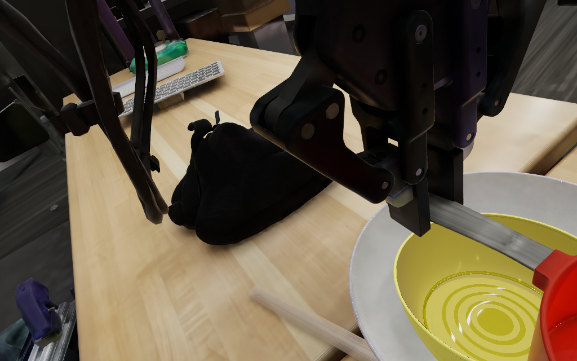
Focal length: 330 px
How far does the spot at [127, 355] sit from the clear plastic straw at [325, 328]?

7.7 inches or so.

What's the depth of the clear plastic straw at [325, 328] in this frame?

Roughly 10.3 inches from the viewpoint.

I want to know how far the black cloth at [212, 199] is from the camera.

Roughly 14.1 inches from the viewpoint.

